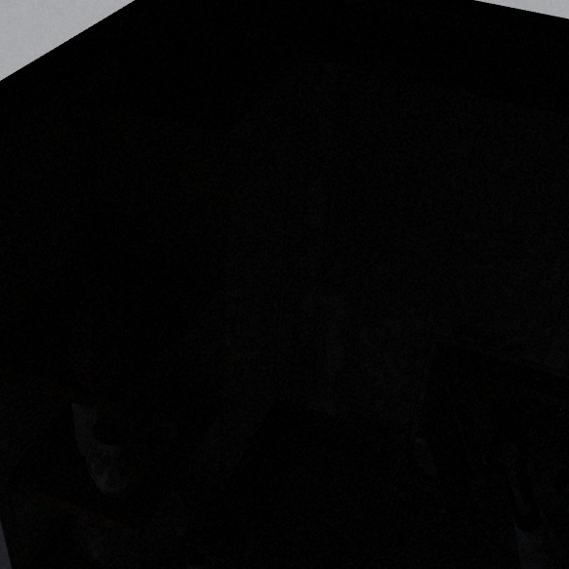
(1) quick q: the spot at pixel (200, 60) under 4.8m from the cam? Write 1 for yes and 0 for no.
Solution: 1
(2) Looking at this photo, what's the depth of the spot at pixel (150, 88)? Roughly is fine. Reply in plain English.
Solution: From the viewpoint of this photo, the spot at pixel (150, 88) is 1.8m away.
(3) Measure how far the spot at pixel (552, 83) and the spot at pixel (200, 60) are from each other. Roughly is fine. Reply in plain English.
Solution: A string stretched from the spot at pixel (552, 83) to the spot at pixel (200, 60) would measure 0.8m.
